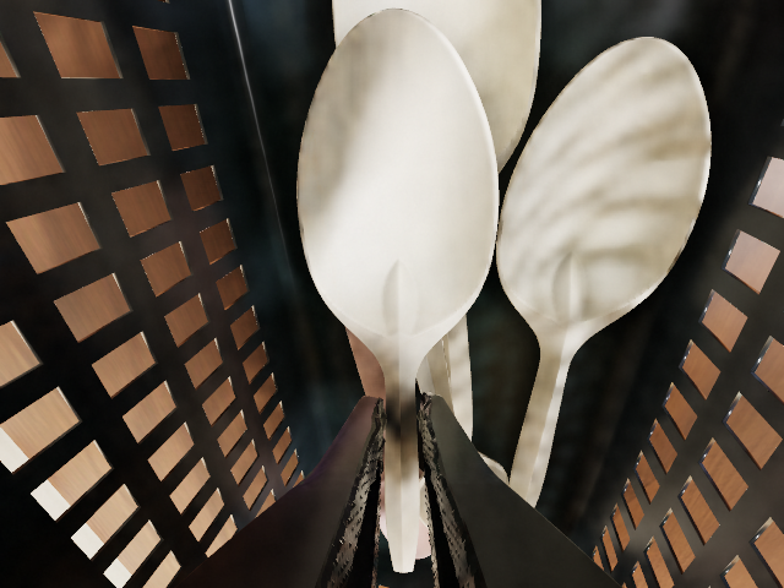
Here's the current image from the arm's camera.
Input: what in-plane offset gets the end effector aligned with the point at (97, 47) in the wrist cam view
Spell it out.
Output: three inches to the left, then three inches up
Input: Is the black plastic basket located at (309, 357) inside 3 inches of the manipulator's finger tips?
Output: yes
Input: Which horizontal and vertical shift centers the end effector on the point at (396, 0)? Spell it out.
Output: zero inches to the left, then four inches up
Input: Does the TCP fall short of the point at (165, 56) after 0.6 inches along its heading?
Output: yes
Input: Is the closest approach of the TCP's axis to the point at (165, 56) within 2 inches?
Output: no
